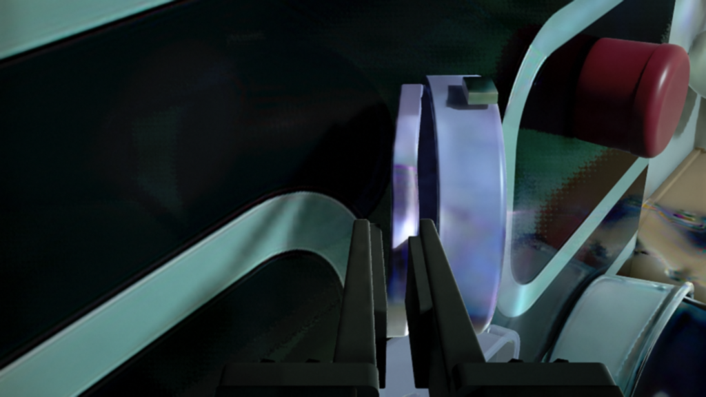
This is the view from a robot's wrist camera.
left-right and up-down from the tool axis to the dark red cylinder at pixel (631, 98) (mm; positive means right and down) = 150, 23
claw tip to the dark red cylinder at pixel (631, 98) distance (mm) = 272
